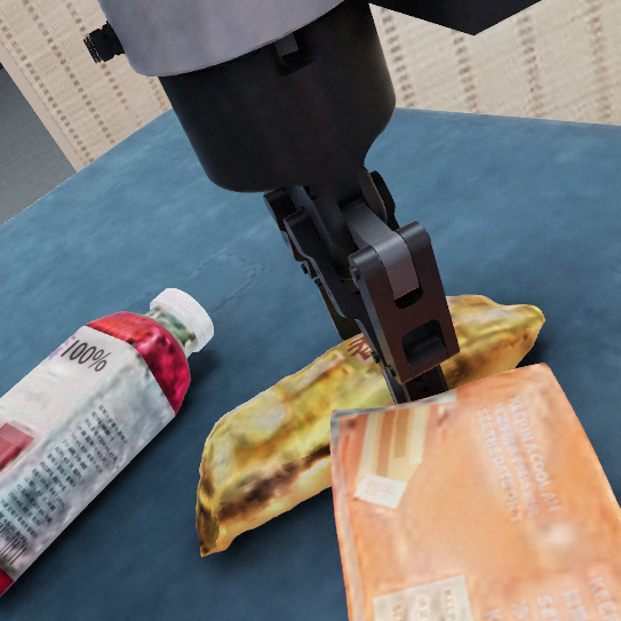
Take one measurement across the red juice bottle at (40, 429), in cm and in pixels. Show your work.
Physical size ≈ 7.0 cm
Endpoints: (5, 394), (101, 490)
Size in the image = sqrt((101 - 5)^2 + (490 - 394)^2) = 136 px
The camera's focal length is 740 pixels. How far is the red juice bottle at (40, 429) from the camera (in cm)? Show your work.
Distance from the camera = focal length * physical size / size in the image = 740 * 7.0 / 136 = 38.1 cm
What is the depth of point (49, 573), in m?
0.355
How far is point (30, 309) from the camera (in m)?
0.576
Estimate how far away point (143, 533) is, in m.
0.352
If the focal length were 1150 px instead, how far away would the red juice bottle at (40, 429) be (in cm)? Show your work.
Distance from the camera = focal length * physical size / size in the image = 1150 * 7.0 / 136 = 59.2 cm
